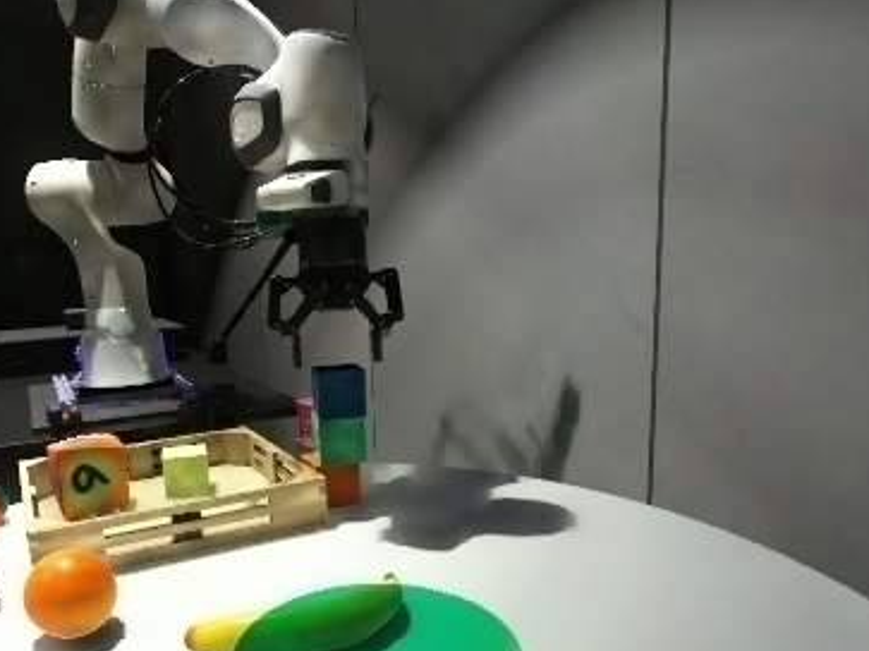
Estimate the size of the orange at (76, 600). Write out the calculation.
Physical size: about 6.8 cm
Edge pixels: (38, 562), (100, 624)
Size in pixels = sqrt((100 - 38)^2 + (624 - 562)^2) = 88 px
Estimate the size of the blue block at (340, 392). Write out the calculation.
Physical size: about 6.5 cm
Edge pixels: (311, 392), (366, 392)
Size in pixels = 366 - 311 = 55 px
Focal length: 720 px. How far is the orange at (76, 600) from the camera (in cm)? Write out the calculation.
Distance from the camera = focal length * physical size / size in pixels = 720 * 6.8 / 88 = 55.6 cm
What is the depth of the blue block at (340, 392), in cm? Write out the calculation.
Distance from the camera = focal length * physical size / size in pixels = 720 * 6.5 / 55 = 85.1 cm
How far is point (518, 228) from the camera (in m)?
1.710
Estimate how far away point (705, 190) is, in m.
1.242
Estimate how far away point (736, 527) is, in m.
1.276
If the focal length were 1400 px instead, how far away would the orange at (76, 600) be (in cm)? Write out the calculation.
Distance from the camera = focal length * physical size / size in pixels = 1400 * 6.8 / 88 = 108.2 cm
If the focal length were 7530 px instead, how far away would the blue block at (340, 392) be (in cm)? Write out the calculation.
Distance from the camera = focal length * physical size / size in pixels = 7530 * 6.5 / 55 = 889.9 cm
